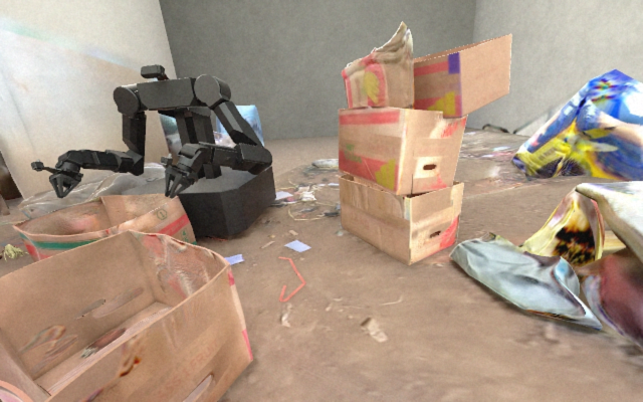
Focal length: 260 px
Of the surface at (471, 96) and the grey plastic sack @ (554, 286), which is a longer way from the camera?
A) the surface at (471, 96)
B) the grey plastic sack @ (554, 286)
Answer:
A
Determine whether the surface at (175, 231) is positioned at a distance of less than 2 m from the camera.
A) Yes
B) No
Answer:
A
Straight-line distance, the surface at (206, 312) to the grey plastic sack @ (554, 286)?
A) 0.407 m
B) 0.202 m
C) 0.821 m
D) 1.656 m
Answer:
C
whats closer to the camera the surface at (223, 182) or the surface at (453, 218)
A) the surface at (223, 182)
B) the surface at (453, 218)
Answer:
B
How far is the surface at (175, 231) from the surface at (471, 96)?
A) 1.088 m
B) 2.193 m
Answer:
A
